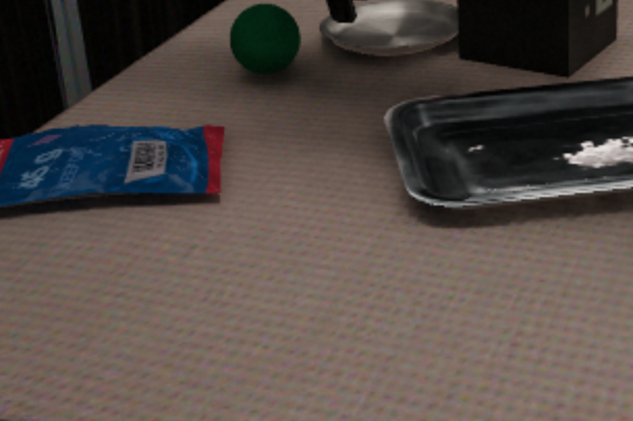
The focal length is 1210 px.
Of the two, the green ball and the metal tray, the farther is the green ball.
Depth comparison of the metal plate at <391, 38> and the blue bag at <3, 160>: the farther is the metal plate.
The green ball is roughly 0.062 m across.
